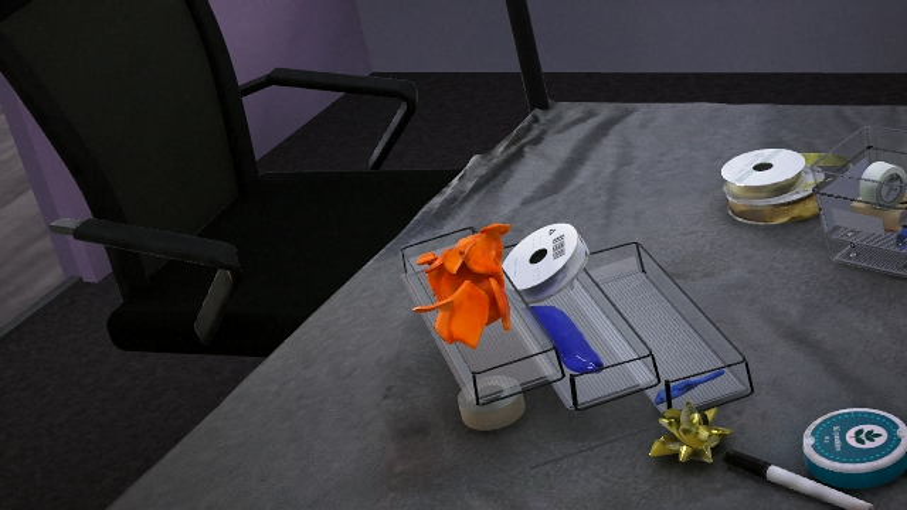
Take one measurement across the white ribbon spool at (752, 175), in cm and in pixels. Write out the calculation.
True size ≈ 8.5 cm
Endpoints: (722, 175), (806, 175)
Size in pixels = 806 - 722 = 84 px
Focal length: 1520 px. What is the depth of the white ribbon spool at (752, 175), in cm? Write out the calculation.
Depth = focal length × true size / size in pixels = 1520 × 8.5 / 84 = 153.8 cm
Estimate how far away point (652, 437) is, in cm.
122.1
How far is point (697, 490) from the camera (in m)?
1.147
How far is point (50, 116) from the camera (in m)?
2.118
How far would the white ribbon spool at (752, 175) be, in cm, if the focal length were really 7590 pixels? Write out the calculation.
Depth = focal length × true size / size in pixels = 7590 × 8.5 / 84 = 768.0 cm
